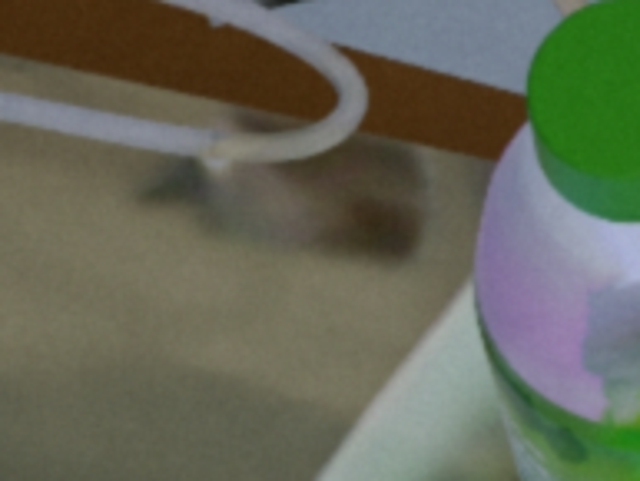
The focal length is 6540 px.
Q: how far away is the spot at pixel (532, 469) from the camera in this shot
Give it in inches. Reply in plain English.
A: Roughly 42.4 inches.
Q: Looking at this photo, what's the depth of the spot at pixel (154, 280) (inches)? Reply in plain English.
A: Looks like 45.7 inches.
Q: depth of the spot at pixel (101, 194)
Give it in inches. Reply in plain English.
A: 45.9 inches, roughly.
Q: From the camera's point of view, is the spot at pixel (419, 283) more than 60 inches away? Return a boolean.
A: False
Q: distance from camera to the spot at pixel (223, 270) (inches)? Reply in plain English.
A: 45.7 inches or so.
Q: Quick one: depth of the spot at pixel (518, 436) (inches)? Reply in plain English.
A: The depth is 42.1 inches.
